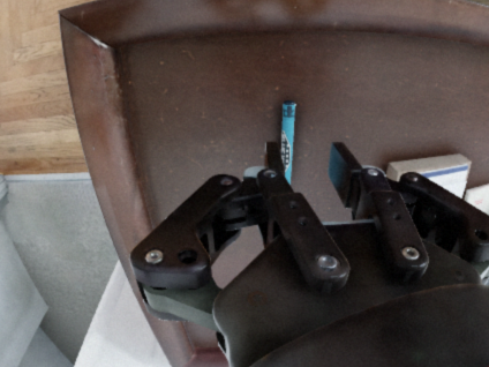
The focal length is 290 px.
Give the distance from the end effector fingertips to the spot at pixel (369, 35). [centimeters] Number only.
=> 10.1
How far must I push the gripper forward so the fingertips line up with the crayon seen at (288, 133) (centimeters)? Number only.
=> 3.7
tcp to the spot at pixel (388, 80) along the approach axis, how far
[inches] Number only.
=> 1.9
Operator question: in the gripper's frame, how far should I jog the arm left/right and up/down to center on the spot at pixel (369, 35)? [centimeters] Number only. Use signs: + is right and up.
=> (5.4, 7.1)
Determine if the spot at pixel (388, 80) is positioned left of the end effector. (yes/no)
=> no
